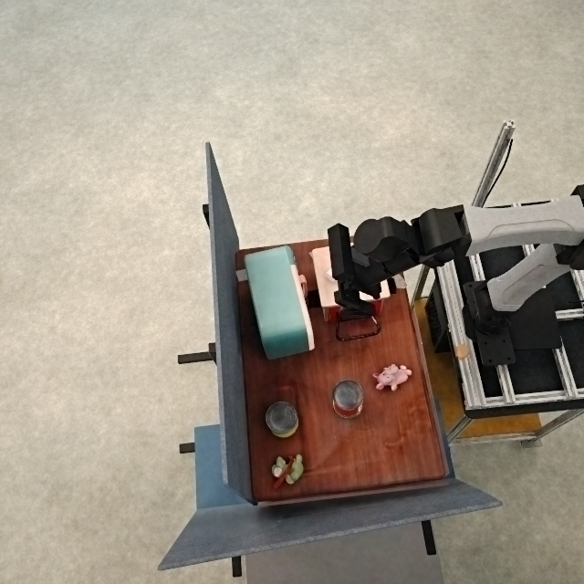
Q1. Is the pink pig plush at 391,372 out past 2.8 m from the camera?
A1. no

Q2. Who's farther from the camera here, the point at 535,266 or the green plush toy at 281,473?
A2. the green plush toy at 281,473

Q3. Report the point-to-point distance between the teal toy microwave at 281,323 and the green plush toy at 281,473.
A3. 0.31 m

